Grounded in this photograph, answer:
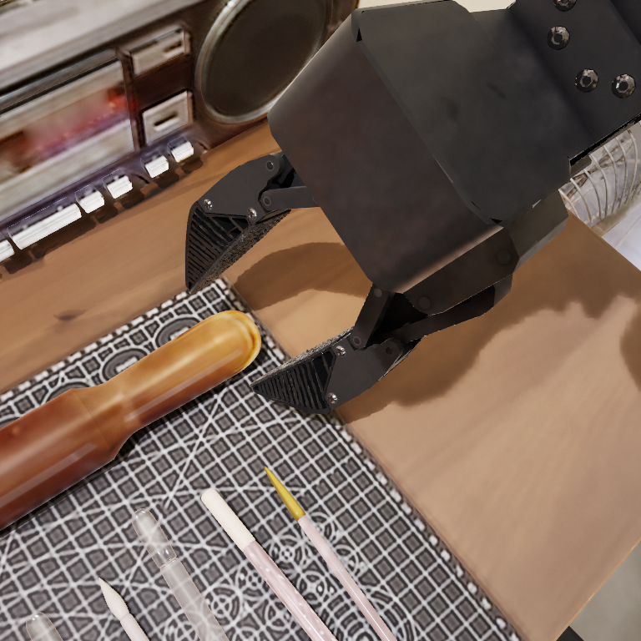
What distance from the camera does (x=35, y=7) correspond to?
335 mm

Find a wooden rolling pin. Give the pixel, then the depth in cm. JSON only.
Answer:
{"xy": [56, 451], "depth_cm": 33.5}

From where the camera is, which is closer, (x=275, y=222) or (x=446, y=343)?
(x=275, y=222)

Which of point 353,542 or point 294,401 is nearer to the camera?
point 294,401

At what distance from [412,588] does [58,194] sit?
0.959ft

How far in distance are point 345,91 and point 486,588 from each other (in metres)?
0.313

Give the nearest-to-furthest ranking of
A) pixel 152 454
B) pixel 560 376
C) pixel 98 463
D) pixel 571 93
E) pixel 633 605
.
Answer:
pixel 571 93 → pixel 98 463 → pixel 152 454 → pixel 560 376 → pixel 633 605

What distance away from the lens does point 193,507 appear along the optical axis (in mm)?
368

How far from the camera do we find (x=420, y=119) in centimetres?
12.2

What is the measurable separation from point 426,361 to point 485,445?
0.194 feet

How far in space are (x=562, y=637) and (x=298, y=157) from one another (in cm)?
81.5

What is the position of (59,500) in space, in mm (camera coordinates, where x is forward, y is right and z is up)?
(362, -131, -91)

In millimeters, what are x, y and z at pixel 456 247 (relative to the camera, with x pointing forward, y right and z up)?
(129, 24, 13)

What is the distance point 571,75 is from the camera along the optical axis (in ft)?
0.556

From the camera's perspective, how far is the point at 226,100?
458mm

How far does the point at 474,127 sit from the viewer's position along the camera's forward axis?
0.435 feet

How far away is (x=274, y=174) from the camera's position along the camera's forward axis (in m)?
0.287

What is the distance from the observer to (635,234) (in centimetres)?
148.8
